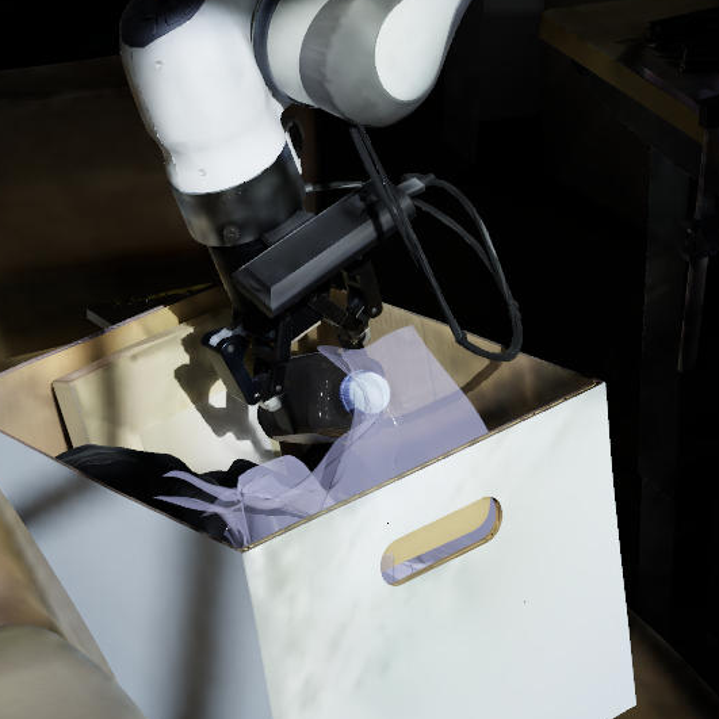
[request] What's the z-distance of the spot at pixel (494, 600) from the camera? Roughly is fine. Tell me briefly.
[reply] 1.9 m.
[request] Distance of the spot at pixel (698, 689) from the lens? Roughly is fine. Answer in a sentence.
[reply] I'd say 2.1 m.
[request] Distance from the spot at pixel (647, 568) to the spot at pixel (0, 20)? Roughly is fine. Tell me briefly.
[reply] roughly 1.3 m
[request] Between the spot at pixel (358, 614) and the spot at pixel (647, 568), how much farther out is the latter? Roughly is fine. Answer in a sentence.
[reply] Depth difference is 1.0 m.
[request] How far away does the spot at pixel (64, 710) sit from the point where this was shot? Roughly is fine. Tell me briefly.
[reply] Looks like 1.3 m.
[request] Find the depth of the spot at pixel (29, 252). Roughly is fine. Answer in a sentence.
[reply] It's roughly 2.7 m from the lens.
